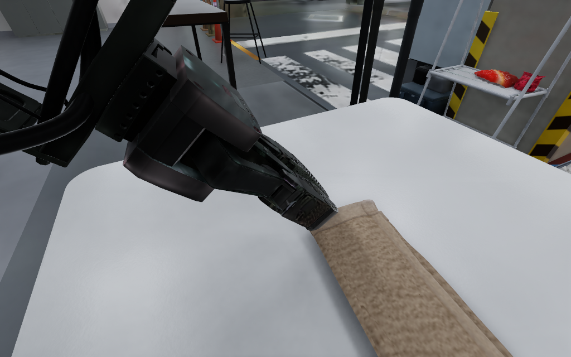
Need the camera-distance difference: the post at [395, 91] minus the rack at [478, 83]. Give it in m.
0.335
Estimate the distance that separates the rack at [478, 83] and the post at [395, 91]. Give it in m.
0.486
So how far away from us is the spot at [14, 144] in this picture in m?
0.095
In this picture, how far from the camera is the spot at [469, 327] in m?
0.176
how far away is the spot at [276, 345] from the camera in this shot
Give it in m.
0.186
Say the depth of the spot at [409, 234]. Give it in m.
0.261
The spot at [179, 13] and the spot at [434, 352]: which of them is farther from the lens?
spot at [179, 13]
Compute the depth of the spot at [19, 262] in camera coordinates. Give it in m.
1.154
